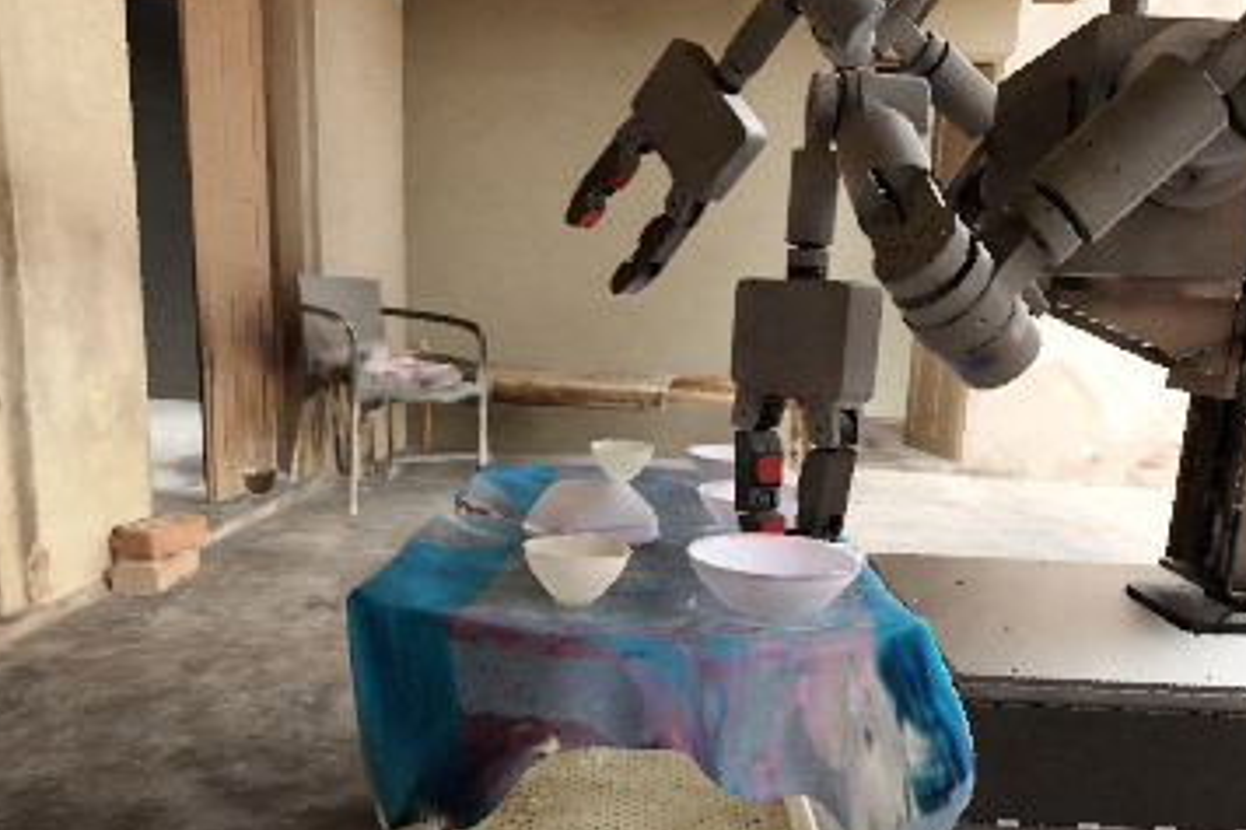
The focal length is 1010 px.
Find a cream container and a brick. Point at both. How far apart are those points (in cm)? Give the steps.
Cream container: pixel (554, 562), depth ≈ 87.4 cm
Brick: pixel (162, 527), depth ≈ 250.4 cm
Offset across the image ≈ 115.6 cm
Depth offset = 250.4 - 87.4 = 163.0 cm
Total distance = √(offset across the image² + depth offset²) = √(115.6² + 163.0²) = 199.8 cm
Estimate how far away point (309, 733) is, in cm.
173.7
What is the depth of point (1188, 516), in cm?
128.2
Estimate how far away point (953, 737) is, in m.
0.867
